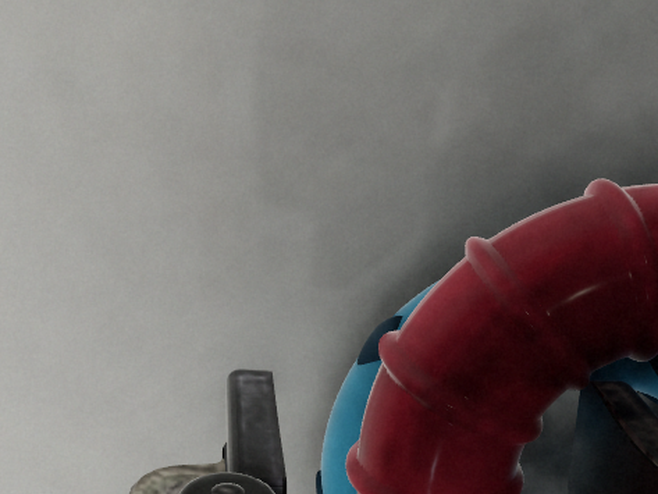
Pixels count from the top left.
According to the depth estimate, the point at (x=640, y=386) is 0.19 m from the camera.
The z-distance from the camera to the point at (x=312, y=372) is 0.22 m.
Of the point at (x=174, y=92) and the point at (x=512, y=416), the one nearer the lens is the point at (x=512, y=416).
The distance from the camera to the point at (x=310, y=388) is 0.22 m.
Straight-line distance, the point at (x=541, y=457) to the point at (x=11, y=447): 0.11 m.
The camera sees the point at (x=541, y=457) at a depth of 0.23 m.
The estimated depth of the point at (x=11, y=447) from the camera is 0.22 m.
